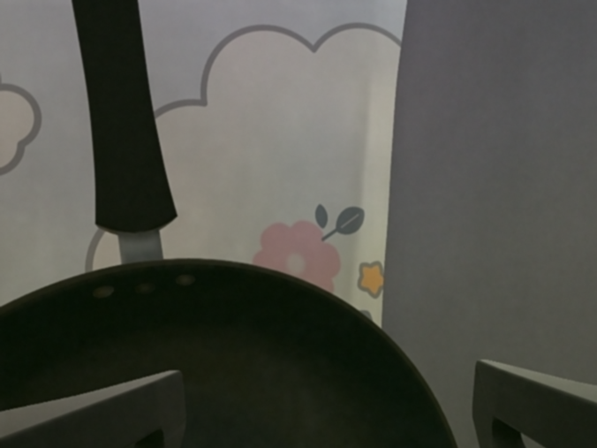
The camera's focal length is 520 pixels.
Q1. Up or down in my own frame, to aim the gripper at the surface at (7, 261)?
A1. Move down.

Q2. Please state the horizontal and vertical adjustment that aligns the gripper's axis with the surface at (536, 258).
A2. The alignment correction needed for the surface at (536, 258) in gripper coordinates is 5.3 inches right and 1.4 inches down.

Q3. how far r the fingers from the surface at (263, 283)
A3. That's about 6.3 inches.

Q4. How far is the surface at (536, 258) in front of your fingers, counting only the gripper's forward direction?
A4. I'd say 9.0 inches.

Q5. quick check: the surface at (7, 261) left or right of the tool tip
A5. Should be left.

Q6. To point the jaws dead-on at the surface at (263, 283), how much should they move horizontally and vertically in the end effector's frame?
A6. It's 1.5 inches left and 1.1 inches down in the gripper's frame.

